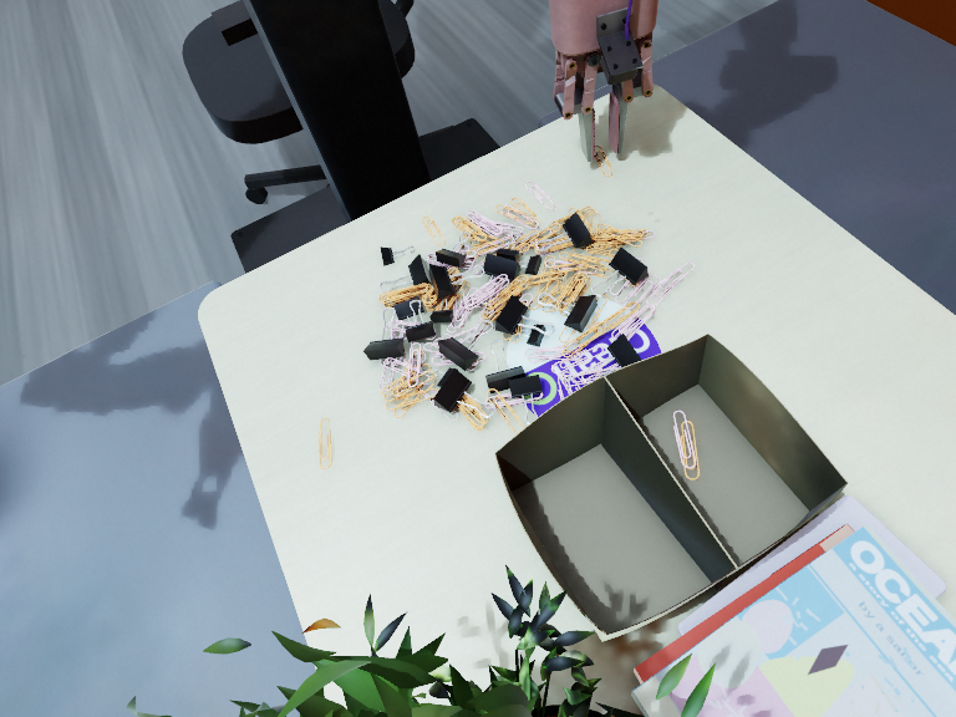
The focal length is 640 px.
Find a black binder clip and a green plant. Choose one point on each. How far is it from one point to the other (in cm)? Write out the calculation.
Black binder clip: pixel (452, 386), depth: about 52.1 cm
Green plant: pixel (379, 686), depth: about 13.8 cm
Offset in the image plane: about 4.8 cm
Depth offset = 52.1 - 13.8 = 38.3 cm
Straight-line distance = sqrt(offset in the image plane^2 + depth offset^2) = sqrt(4.8^2 + 38.3^2) = 38.6 cm
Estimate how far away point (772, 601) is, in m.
0.372
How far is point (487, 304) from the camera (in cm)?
57.2
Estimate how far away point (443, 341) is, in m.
0.541
